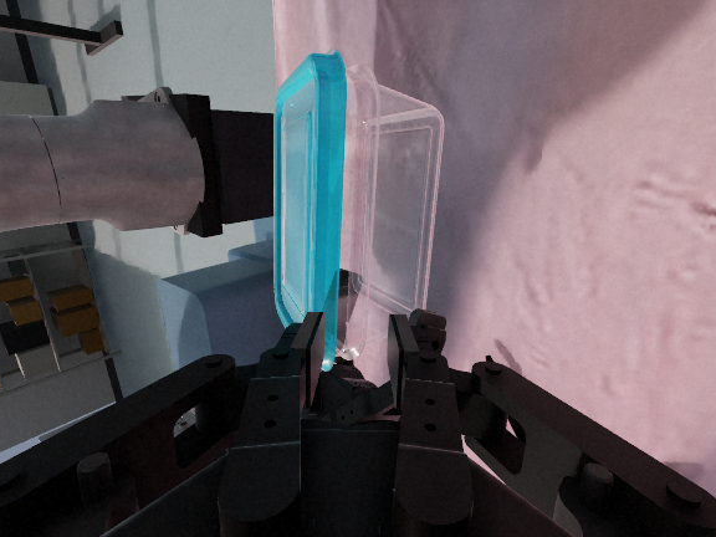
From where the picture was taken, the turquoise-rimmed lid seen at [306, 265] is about 178 mm away.
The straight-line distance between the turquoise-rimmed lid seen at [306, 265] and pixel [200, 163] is 342 mm.
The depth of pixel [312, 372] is 128 mm.
